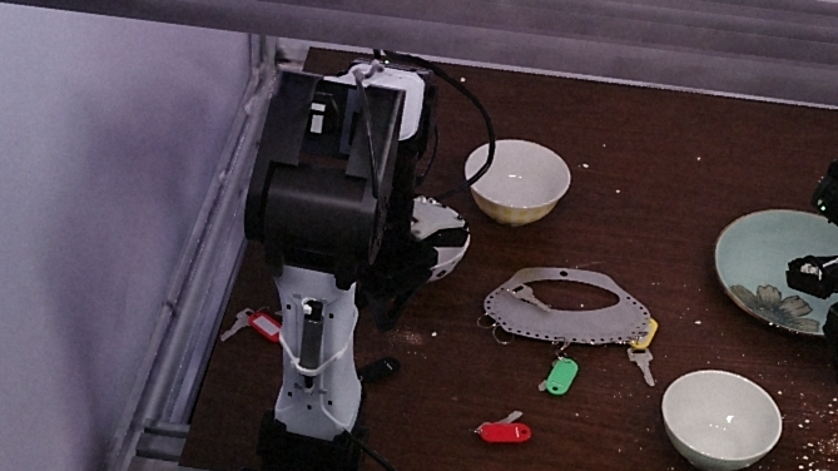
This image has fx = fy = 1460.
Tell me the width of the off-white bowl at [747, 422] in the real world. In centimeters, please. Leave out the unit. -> 11
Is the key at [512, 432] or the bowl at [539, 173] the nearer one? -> key
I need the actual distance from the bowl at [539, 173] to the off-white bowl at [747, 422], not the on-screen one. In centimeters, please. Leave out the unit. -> 40
